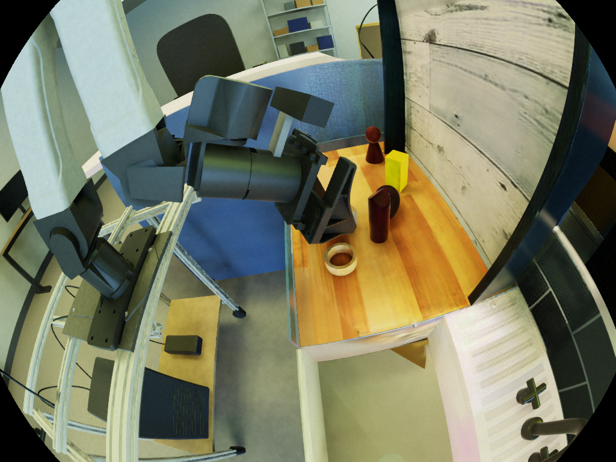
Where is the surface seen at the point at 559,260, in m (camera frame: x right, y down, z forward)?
(0.248, 0.029, 0.132)

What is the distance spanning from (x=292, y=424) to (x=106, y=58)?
2.863 ft

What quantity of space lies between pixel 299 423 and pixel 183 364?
1.342 ft

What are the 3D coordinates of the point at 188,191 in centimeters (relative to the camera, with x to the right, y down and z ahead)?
(-22.4, -7.4, 39.6)

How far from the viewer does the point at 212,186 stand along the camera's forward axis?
20.2 cm

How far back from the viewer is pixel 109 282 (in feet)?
0.698

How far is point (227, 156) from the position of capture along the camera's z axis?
200 millimetres

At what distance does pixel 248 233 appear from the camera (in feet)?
2.619

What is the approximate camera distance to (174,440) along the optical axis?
1.330 feet

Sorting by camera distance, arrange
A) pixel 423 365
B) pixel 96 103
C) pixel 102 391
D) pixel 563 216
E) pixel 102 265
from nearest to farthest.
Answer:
pixel 96 103, pixel 102 265, pixel 423 365, pixel 102 391, pixel 563 216

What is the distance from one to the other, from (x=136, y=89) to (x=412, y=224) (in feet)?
1.162

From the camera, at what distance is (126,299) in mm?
223

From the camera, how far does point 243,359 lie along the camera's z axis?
73.7 cm

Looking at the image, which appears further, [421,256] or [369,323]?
[421,256]

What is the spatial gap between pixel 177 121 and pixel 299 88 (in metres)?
0.314

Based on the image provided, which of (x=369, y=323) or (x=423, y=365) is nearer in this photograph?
(x=369, y=323)

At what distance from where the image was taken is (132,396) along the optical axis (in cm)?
15.8
